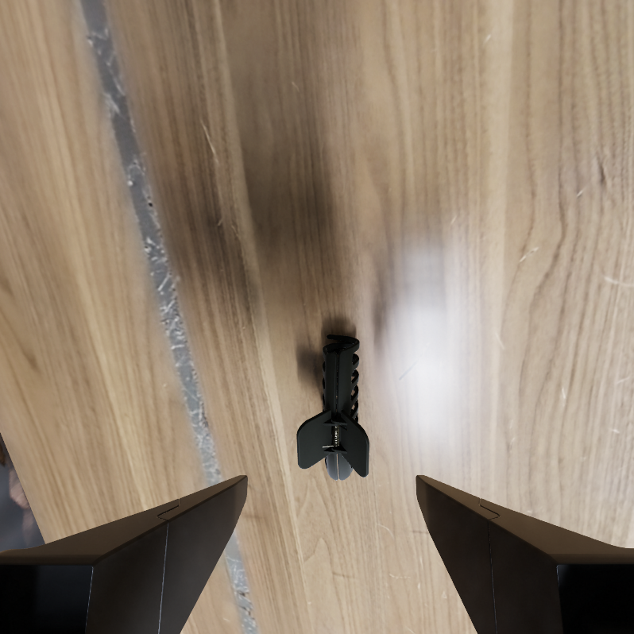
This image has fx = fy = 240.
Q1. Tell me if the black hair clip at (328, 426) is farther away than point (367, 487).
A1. No

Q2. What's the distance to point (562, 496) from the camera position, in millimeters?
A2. Roughly 190 millimeters

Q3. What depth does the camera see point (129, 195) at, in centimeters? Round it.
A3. Roughly 19 centimeters

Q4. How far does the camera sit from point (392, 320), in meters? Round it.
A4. Roughly 0.17 meters

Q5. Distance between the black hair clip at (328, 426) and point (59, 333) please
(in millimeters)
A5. Roughly 274 millimeters

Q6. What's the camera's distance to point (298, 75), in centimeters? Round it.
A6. Roughly 13 centimeters

